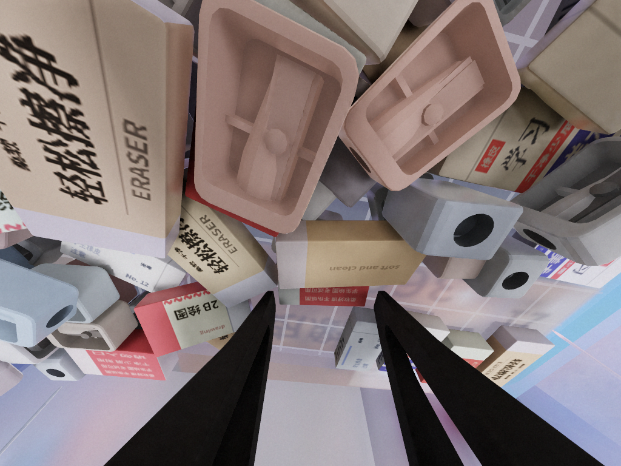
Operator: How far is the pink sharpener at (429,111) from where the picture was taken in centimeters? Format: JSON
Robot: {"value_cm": 3.6}
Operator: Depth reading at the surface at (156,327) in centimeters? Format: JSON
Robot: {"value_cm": 8.0}
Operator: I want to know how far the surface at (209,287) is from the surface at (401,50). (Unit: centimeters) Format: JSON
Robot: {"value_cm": 9.7}
